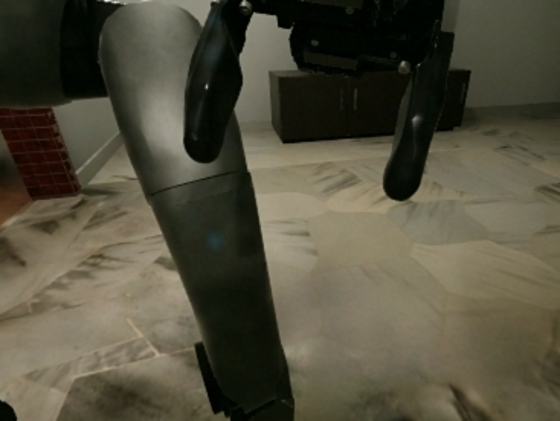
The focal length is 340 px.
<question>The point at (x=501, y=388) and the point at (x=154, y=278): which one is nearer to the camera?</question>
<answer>point at (x=501, y=388)</answer>
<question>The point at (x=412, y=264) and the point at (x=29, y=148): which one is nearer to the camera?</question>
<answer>point at (x=412, y=264)</answer>
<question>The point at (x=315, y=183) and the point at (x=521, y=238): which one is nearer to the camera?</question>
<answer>point at (x=521, y=238)</answer>
